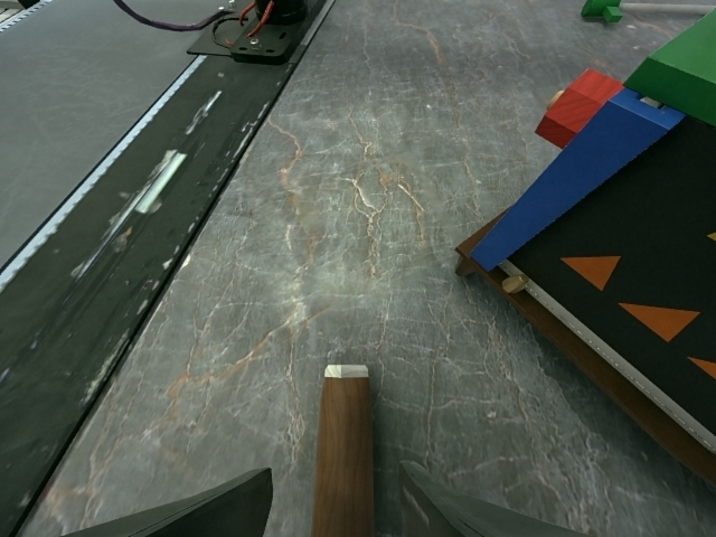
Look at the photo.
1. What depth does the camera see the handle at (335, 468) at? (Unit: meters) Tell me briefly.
That's 0.098 m.
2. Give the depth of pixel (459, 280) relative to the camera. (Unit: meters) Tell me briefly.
0.158 m from the camera.
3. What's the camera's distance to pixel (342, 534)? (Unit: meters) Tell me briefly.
Roughly 0.090 m.
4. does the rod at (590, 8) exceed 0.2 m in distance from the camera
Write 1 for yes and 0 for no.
1
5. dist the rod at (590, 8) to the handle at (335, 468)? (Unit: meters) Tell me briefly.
0.528 m
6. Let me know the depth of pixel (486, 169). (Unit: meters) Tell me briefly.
It's about 0.196 m away.
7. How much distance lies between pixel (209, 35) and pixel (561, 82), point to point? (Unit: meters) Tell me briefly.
About 0.434 m, straight-line.
